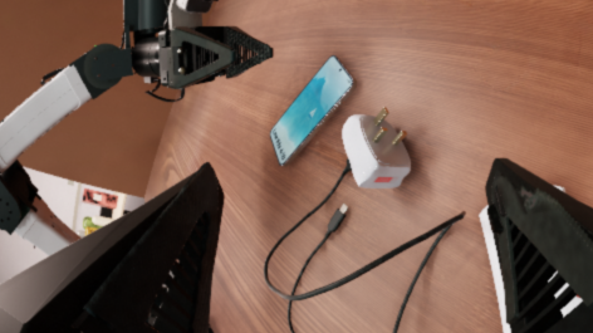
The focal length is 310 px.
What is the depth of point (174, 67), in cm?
29.4
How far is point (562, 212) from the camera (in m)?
0.053
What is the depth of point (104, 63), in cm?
30.5
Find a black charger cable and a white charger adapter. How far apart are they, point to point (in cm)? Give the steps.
Black charger cable: pixel (326, 288), depth ≈ 15.7 cm
White charger adapter: pixel (377, 138), depth ≈ 25.6 cm
Gap in the image plane ≈ 9.2 cm
Depth gap = 25.6 − 15.7 = 9.9 cm
Total distance = √(gap in the image plane² + depth gap²) = √(9.2² + 9.9²) = 13.5 cm
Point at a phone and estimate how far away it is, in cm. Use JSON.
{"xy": [327, 79], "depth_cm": 37.9}
